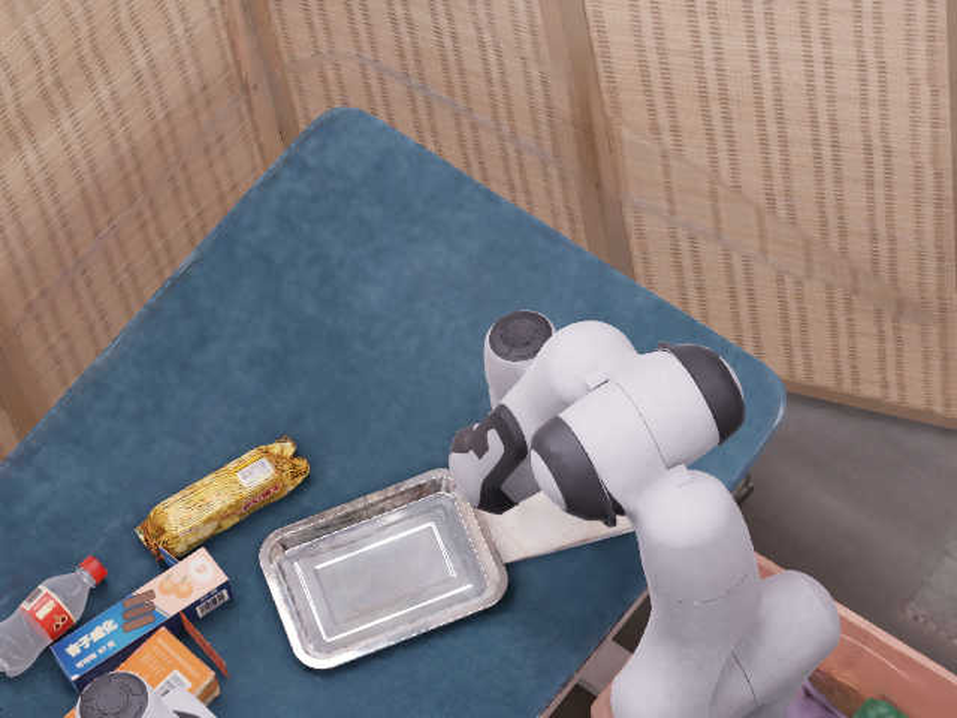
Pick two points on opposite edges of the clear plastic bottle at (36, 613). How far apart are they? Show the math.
Physical span ~ 5.6 cm
Edges: (24, 601), (59, 637)
Apparent span = sqrt((59 - 24)**2 + (637 - 601)**2) = 50 px
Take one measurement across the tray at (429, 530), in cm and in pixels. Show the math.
Physical span ~ 25.9 cm
Edges: (276, 609), (488, 528)
Apparent span = sqrt((488 - 276)**2 + (609 - 528)**2) = 227 px
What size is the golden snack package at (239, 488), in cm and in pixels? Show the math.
Physical span ~ 19.7 cm
Edges: (146, 544), (292, 457)
Apparent span = sqrt((292 - 146)**2 + (544 - 457)**2) = 170 px
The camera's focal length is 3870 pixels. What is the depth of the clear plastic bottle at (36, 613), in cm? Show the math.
Depth = focal length * physical span / apparent span = 3870 * 5.6 / 50 = 433.4 cm
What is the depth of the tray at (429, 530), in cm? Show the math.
Depth = focal length * physical span / apparent span = 3870 * 25.9 / 227 = 441.6 cm
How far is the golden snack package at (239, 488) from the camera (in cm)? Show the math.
Depth = focal length * physical span / apparent span = 3870 * 19.7 / 170 = 448.5 cm
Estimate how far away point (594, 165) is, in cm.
486.4
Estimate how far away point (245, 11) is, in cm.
500.5
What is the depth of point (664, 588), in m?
3.786
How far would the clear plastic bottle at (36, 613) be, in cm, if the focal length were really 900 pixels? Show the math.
Depth = focal length * physical span / apparent span = 900 * 5.6 / 50 = 100.8 cm
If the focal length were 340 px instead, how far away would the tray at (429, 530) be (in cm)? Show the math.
Depth = focal length * physical span / apparent span = 340 * 25.9 / 227 = 38.8 cm
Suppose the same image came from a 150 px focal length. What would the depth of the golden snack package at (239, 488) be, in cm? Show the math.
Depth = focal length * physical span / apparent span = 150 * 19.7 / 170 = 17.4 cm
